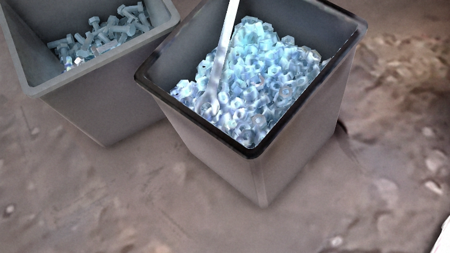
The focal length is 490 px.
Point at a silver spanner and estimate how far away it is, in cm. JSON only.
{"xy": [226, 35], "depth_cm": 36.8}
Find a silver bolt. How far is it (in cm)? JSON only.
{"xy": [111, 43], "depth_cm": 44.6}
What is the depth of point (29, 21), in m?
0.446
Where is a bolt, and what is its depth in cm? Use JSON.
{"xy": [84, 49], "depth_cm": 44.1}
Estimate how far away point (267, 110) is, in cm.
35.4
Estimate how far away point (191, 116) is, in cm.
32.2
